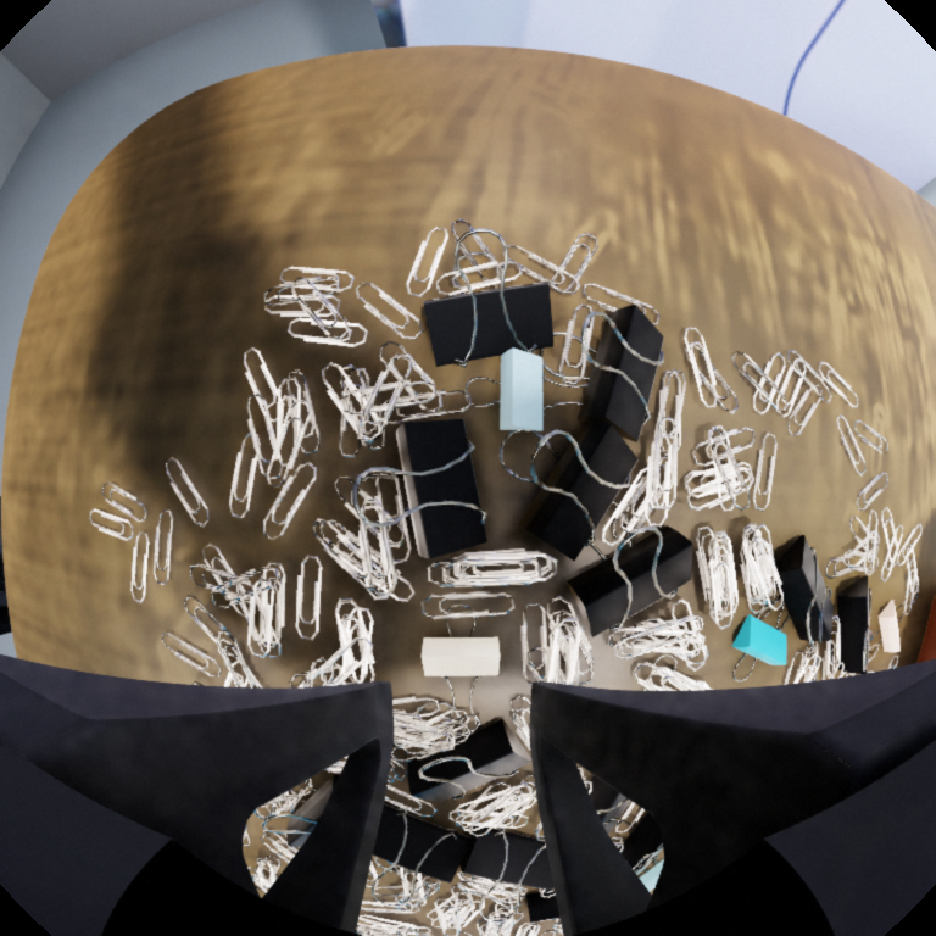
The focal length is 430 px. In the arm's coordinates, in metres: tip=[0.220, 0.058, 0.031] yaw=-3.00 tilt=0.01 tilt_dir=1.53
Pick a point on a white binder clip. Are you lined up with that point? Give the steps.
White binder clip: at (450, 648)
Going straight down, the gripper lands at: (462, 667)
Error right in the image: about -0.003 m
Error up in the image: about 0.006 m
Image right, in the arm's axes = (cos(yaw), sin(yaw)) = (cos(-3.00), sin(-3.00)) = (-0.990, -0.141)
Image up, in the arm's axes = (-sin(yaw), cos(yaw)) = (0.141, -0.990)
Move = error right * image right + error up * image up = -0.003 * (-0.990, -0.141) + 0.006 * (0.141, -0.990) = (0.004, -0.006) m
Goal = tip + move = (0.220, 0.058) + (0.004, -0.006) = (0.224, 0.052) m
Length of the move = sqrt(0.004^2 + (-0.006)^2) = 0.007 m
Lined up (within 0.02 m)? 0.007 < 0.02, so yes
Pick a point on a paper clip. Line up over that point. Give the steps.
Paper clip: at (455, 597)
Going straight down, the gripper lands at: (462, 667)
Error right in the image: about -0.001 m
Error up in the image: about 0.018 m
Image right, in the arm's axes = (cos(yaw), sin(yaw)) = (cos(-3.00), sin(-3.00)) = (-0.990, -0.141)
Image up, in the arm's axes = (-sin(yaw), cos(yaw)) = (0.141, -0.990)
Move = error right * image right + error up * image up = -0.001 * (-0.990, -0.141) + 0.018 * (0.141, -0.990) = (0.004, -0.018) m
Goal = tip + move = (0.220, 0.058) + (0.004, -0.018) = (0.224, 0.040) m
Length of the move = sqrt(0.004^2 + (-0.018)^2) = 0.018 m
Lined up to begin with (within 0.02 m)? 0.018 < 0.02, so yes
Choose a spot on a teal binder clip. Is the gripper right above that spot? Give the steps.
Teal binder clip: at (757, 633)
Going straight down, the gripper lands at: (462, 667)
Error right in the image: about 0.090 m
Error up in the image: about 0.001 m
Image right, in the arm's axes = (cos(yaw), sin(yaw)) = (cos(-3.00), sin(-3.00)) = (-0.990, -0.141)
Image up, in the arm's axes = (-sin(yaw), cos(yaw)) = (0.141, -0.990)
Move = error right * image right + error up * image up = 0.090 * (-0.990, -0.141) + 0.001 * (0.141, -0.990) = (-0.089, -0.014) m
Goal = tip + move = (0.220, 0.058) + (-0.089, -0.014) = (0.131, 0.044) m
Length of the move = sqrt((-0.089)^2 + (-0.014)^2) = 0.090 m
Lined up (within 0.02 m)? 0.090 >= 0.02, so no
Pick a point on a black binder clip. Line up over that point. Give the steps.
Black binder clip: at (394, 841)
Going straight down, the gripper lands at: (462, 667)
Error right in the image: about -0.021 m
Error up in the image: about -0.065 m
Image right, in the arm's axes = (cos(yaw), sin(yaw)) = (cos(-3.00), sin(-3.00)) = (-0.990, -0.141)
Image up, in the arm's axes = (-sin(yaw), cos(yaw)) = (0.141, -0.990)
Move = error right * image right + error up * image up = -0.021 * (-0.990, -0.141) + (-0.065) * (0.141, -0.990) = (0.012, 0.067) m
Goal = tip + move = (0.220, 0.058) + (0.012, 0.067) = (0.232, 0.125) m
Length of the move = sqrt(0.012^2 + 0.067^2) = 0.068 m
Lined up to begin with (within 0.02 m)? 0.068 >= 0.02, so no
